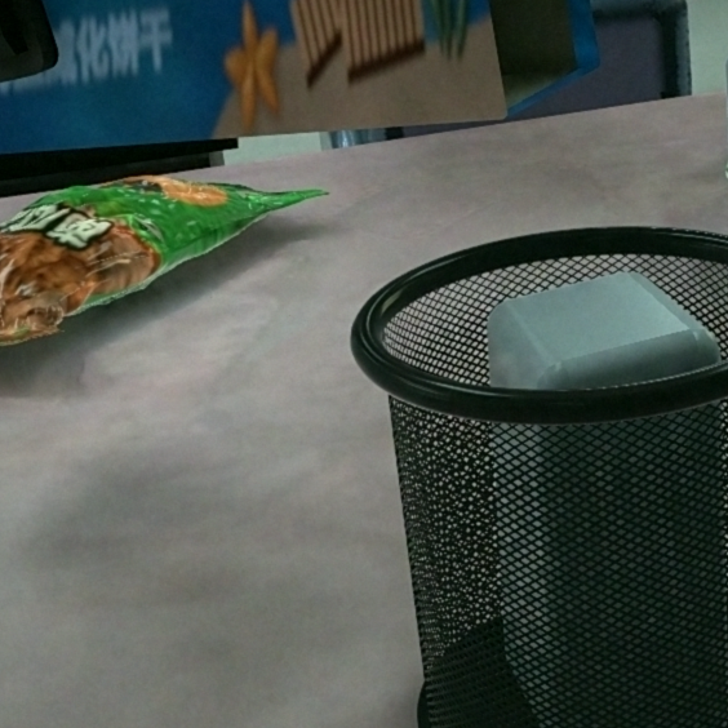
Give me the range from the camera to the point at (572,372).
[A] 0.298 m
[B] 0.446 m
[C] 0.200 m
A
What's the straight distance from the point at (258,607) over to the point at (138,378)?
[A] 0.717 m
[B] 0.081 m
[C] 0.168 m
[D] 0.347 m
C
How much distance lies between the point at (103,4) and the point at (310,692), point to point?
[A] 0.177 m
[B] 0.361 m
A
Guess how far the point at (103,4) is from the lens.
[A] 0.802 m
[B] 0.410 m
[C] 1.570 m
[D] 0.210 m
B
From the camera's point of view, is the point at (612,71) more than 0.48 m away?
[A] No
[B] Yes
B
